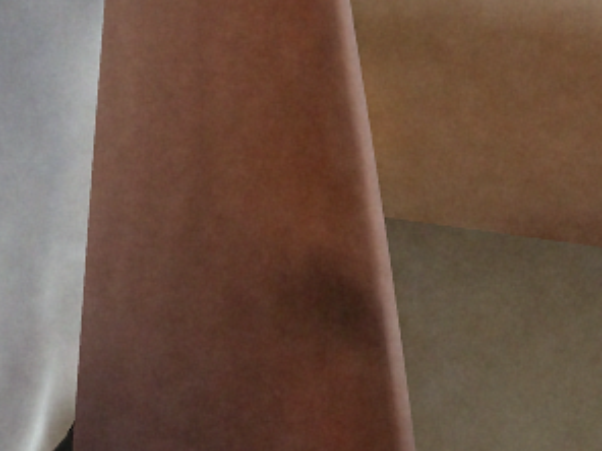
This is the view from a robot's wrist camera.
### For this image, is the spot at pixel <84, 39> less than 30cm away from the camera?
Yes

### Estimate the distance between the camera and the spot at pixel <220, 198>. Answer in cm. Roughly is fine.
That's 8cm.

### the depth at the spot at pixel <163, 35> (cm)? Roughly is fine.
Maybe 8cm.

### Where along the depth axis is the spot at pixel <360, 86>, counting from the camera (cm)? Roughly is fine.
Looks like 9cm.

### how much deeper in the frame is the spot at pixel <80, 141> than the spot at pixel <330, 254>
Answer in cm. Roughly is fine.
18cm farther.

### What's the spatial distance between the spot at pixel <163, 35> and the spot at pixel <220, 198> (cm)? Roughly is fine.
2cm or so.

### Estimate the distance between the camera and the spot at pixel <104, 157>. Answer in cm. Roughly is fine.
Its depth is about 8cm.

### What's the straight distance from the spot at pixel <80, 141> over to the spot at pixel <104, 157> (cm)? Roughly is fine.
Close to 19cm.

